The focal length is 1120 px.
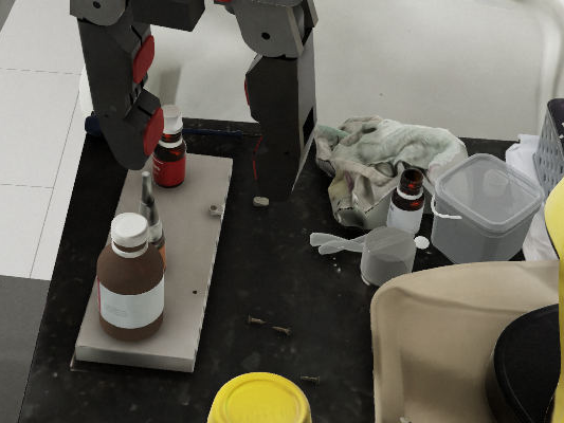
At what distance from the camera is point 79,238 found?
1.05 m

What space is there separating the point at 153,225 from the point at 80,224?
0.14 metres

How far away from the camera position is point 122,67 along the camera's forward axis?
0.79 metres

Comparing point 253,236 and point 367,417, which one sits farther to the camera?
point 253,236

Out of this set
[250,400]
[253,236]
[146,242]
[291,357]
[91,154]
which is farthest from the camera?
[91,154]

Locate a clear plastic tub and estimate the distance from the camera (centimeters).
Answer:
(473,238), 102.2 centimeters

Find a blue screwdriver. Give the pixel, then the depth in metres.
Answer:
(224, 133), 1.161 metres

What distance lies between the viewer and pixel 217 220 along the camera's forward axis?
1.05m

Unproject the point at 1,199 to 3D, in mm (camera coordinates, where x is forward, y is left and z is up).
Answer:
(2585, 645, 28)

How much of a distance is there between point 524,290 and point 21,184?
1813 mm

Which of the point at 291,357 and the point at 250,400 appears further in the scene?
the point at 291,357

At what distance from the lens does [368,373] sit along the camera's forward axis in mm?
955

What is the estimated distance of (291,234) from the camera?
107.3 centimetres

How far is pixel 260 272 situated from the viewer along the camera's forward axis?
1.03 metres

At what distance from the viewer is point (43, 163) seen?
8.815 feet

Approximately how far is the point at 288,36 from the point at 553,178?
46.1 cm

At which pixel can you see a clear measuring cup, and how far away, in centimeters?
[388,242], 102.3 centimeters

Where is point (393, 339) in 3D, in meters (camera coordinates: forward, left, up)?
(0.972, -0.096, -0.111)

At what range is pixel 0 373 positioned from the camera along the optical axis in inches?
67.53

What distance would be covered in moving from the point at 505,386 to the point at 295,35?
357mm

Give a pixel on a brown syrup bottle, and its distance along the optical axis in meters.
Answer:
[133,282], 0.890 meters
